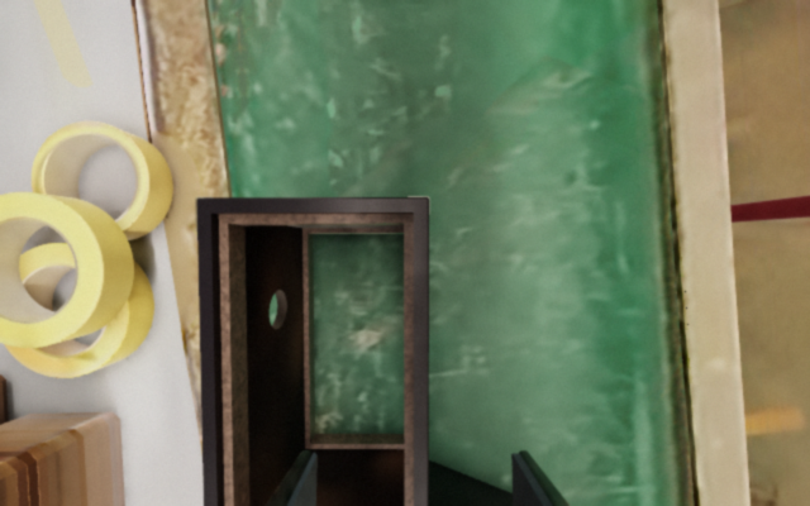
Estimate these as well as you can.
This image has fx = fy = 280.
I'm trying to aim at the yellow tape roll at [57, 152] — tell me the sideways and up/down shift.
[A] 11.5 inches left, 7.2 inches up
[B] 11.5 inches right, 7.2 inches down
[C] 11.5 inches left, 7.2 inches down
[D] 11.5 inches right, 7.2 inches up
[A]
Which side of the fingers is pixel [705, 325] on, and how far over?
[A] 10.7 inches left
[B] 10.7 inches right
[B]
Could you estimate how far the black wooden box at [241, 356] is from the fingertips of the gripper?
[A] 4.0 inches
[B] 8.3 inches
[C] 35.6 inches
[D] 17.2 inches
[A]
Can you tell me how I should move the hand, sideways, vertically and forward or back, to get to pixel [422, 438]?
0.2 inches right, 0.2 inches up, 0.8 inches forward
